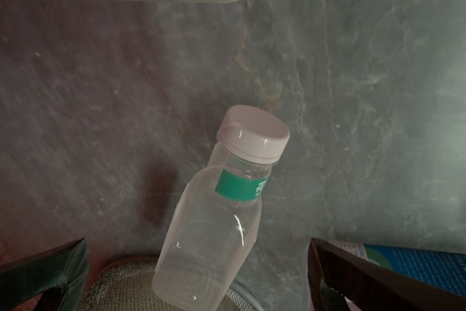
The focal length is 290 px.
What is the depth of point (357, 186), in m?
0.206
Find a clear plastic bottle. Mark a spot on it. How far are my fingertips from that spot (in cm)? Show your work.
Where the fingertips would meet: at (198, 257), depth ≈ 10.0 cm
Clear plastic bottle: at (221, 215), depth ≈ 17.4 cm
Ahead = object depth − fingertip depth = 17.4 − 10.0 = 7.4 cm
Right of the fingertips ≈ 0.8 cm
Down from the fingertips ≈ 0.5 cm
Straight-line distance = √(ahead² + right² + down²) = √(7.4² + 0.8² + 0.5²) = 7.5 cm
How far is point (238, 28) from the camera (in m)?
0.172
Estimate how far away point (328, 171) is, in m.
0.204
